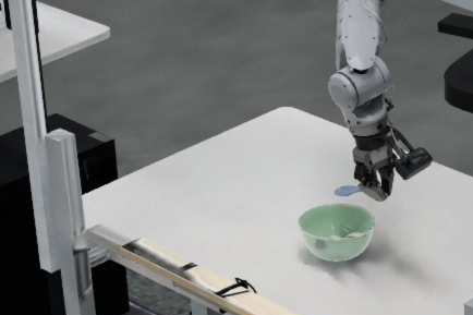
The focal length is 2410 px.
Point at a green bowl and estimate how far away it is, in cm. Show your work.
Pixel: (310, 225)
Opposite edges: (300, 232), (372, 232)
Apparent size = 372 - 300 = 72 px
Real size ≈ 13.9 cm
Depth = focal length · real size / apparent size = 2410 · 13.9 / 72 = 465.3 cm
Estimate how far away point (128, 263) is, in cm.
477.1
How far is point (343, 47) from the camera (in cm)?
452.2
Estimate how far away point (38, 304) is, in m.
5.650
